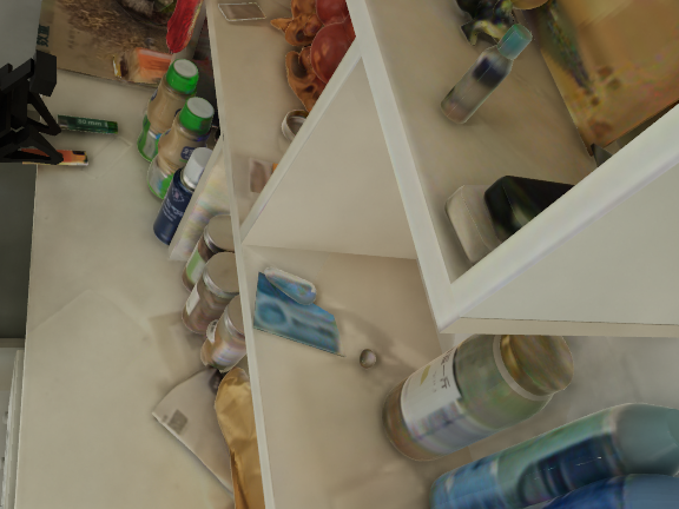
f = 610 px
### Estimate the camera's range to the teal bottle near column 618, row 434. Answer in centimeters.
37 cm, roughly.

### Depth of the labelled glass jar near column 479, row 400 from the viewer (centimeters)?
44 cm.

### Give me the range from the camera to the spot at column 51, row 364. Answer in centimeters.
That's 68 cm.

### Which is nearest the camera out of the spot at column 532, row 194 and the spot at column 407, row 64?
The spot at column 532, row 194 is the nearer one.

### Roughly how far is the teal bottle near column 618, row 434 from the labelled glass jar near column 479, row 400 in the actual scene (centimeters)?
Best guess: 10 cm.

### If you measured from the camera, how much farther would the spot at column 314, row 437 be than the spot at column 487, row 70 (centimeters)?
It's 16 cm deeper.

